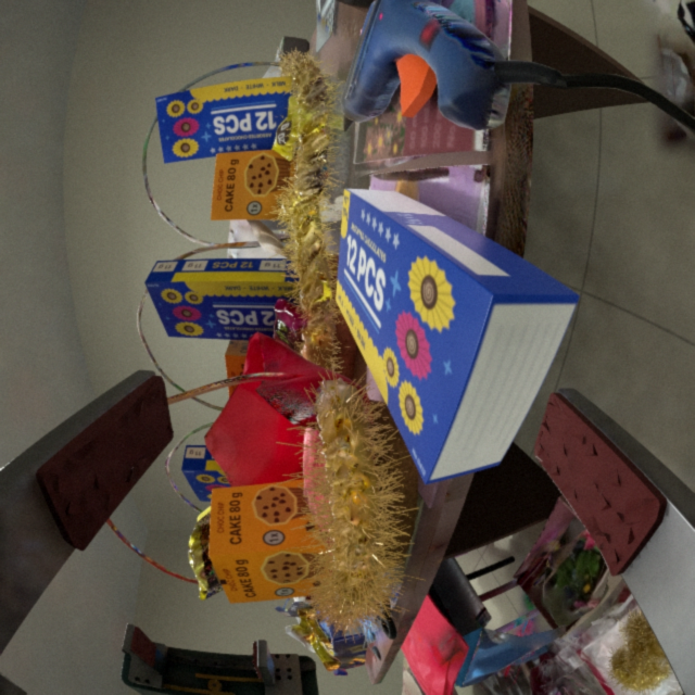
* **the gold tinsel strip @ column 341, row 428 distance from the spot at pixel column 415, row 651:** 40.9 in
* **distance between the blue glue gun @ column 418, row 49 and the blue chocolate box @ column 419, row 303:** 5.2 in
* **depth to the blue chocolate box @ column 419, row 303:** 5.6 in
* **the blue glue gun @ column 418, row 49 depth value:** 5.0 in
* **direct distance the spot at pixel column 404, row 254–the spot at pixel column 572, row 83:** 4.0 in
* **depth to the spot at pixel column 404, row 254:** 6.0 in
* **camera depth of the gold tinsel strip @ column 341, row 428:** 8.3 in
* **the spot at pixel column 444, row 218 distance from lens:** 7.1 in
